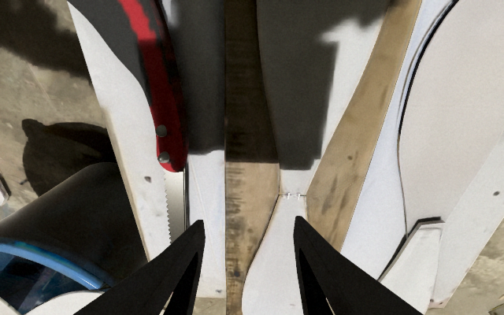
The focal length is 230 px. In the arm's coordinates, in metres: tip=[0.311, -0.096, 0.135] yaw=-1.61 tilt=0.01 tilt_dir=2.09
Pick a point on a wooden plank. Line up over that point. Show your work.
Wooden plank: at (260, 160)
Going straight down, the gripper lands at: (251, 170)
Error right in the image ~ 0.006 m
Error up in the image ~ 0.009 m
Image right, in the arm's axes = (cos(yaw), sin(yaw)) = (cos(-1.61), sin(-1.61)) = (-0.039, -0.999)
Image up, in the arm's axes = (-sin(yaw), cos(yaw)) = (0.999, -0.039)
Move = error right * image right + error up * image up = 0.006 * (-0.039, -0.999) + 0.009 * (0.999, -0.039) = (0.009, -0.006) m
Goal = tip + move = (0.311, -0.096) + (0.009, -0.006) = (0.320, -0.102) m
Distance to move = sqrt(0.009**2 + (-0.006)**2) = 0.011 m
Lined up before moving (within 0.02 m)? 0.011 < 0.02, so yes
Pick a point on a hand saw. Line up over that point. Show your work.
Hand saw: at (150, 37)
Going straight down, the gripper lands at: (251, 170)
Error right in the image ~ -0.055 m
Error up in the image ~ 0.084 m
Image right, in the arm's axes = (cos(yaw), sin(yaw)) = (cos(-1.61), sin(-1.61)) = (-0.039, -0.999)
Image up, in the arm's axes = (-sin(yaw), cos(yaw)) = (0.999, -0.039)
Move = error right * image right + error up * image up = -0.055 * (-0.039, -0.999) + 0.084 * (0.999, -0.039) = (0.086, 0.052) m
Goal = tip + move = (0.311, -0.096) + (0.086, 0.052) = (0.397, -0.044) m
Distance to move = sqrt(0.086**2 + 0.052**2) = 0.100 m
Lined up before moving (within 0.02 m)? 0.100 >= 0.02, so no
